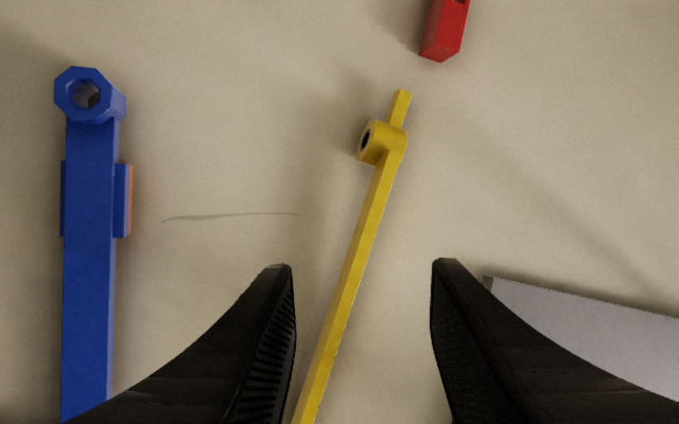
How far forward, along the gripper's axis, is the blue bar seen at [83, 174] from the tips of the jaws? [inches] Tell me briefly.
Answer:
2.3 inches along the approach axis.
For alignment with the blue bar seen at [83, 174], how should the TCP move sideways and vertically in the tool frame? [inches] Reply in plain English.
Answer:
Needs 3.9 inches left and 0.4 inches up to point at the blue bar seen at [83, 174].
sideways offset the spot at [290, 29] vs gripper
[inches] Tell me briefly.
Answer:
1.1 inches left or so.
